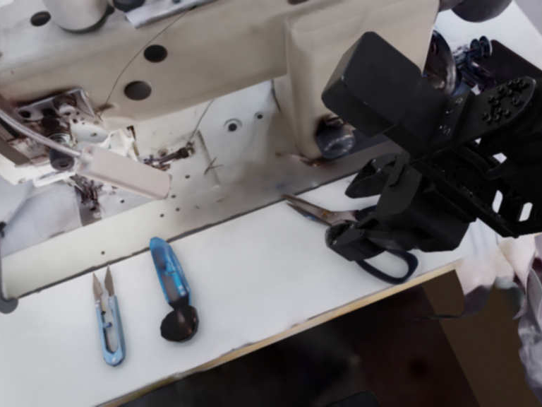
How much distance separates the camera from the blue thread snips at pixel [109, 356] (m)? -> ~0.479 metres
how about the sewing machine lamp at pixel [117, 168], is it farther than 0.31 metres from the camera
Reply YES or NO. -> YES
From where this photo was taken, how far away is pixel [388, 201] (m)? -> ~0.355 metres
